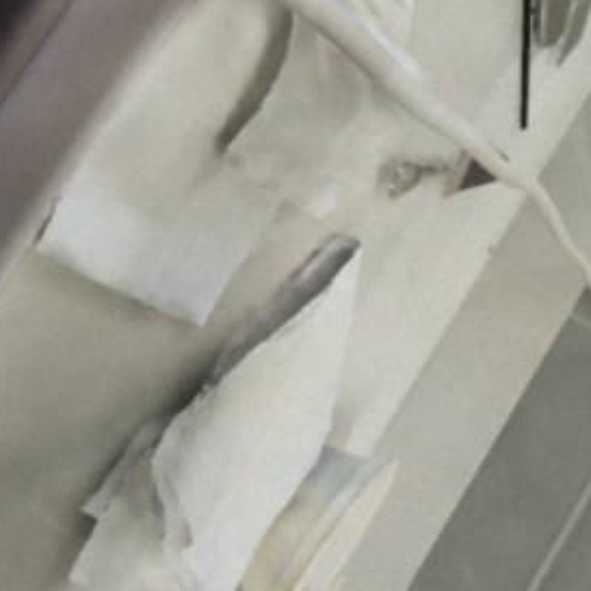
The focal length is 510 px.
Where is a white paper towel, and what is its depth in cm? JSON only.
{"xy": [174, 496], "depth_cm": 19.2}
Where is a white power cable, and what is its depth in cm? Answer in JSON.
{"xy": [317, 5], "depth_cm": 11.8}
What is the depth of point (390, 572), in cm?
57.7
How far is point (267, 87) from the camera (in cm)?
15.5
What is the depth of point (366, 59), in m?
0.13
